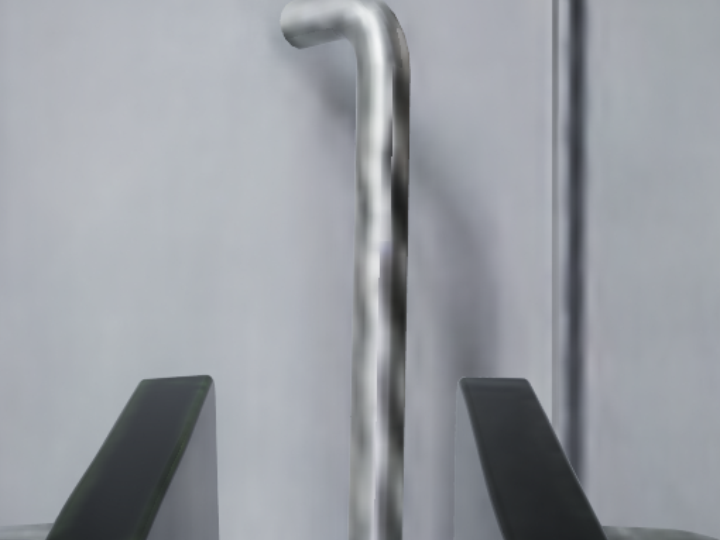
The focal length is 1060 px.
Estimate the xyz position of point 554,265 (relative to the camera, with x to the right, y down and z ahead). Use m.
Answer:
(0.044, -0.001, 0.243)

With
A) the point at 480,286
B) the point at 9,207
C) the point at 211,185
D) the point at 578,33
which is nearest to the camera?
the point at 9,207

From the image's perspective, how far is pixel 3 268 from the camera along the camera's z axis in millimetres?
154

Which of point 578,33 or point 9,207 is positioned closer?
point 9,207

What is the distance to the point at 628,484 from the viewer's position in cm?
26.3

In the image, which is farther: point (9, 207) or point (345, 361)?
point (345, 361)

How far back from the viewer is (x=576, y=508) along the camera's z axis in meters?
0.077

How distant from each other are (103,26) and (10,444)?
65 mm

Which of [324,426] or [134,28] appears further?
[324,426]

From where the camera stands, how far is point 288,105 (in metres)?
0.188

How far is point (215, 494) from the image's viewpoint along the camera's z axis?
105mm

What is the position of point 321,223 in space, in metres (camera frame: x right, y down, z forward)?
(-0.007, -0.009, 0.193)

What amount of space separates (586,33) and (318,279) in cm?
10.4

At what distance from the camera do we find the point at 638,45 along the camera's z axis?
0.267 m

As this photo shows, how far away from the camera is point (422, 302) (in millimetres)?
210

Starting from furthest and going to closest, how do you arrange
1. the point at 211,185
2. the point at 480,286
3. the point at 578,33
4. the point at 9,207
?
the point at 578,33 → the point at 480,286 → the point at 211,185 → the point at 9,207

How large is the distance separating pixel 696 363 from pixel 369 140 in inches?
6.22

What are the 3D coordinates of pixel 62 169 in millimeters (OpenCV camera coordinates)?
(-45, -15, 160)

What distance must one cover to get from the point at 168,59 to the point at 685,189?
0.527 feet

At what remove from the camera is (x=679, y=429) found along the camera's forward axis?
278 mm

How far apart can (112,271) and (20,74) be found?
3.3 centimetres

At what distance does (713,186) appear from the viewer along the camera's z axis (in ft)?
0.951
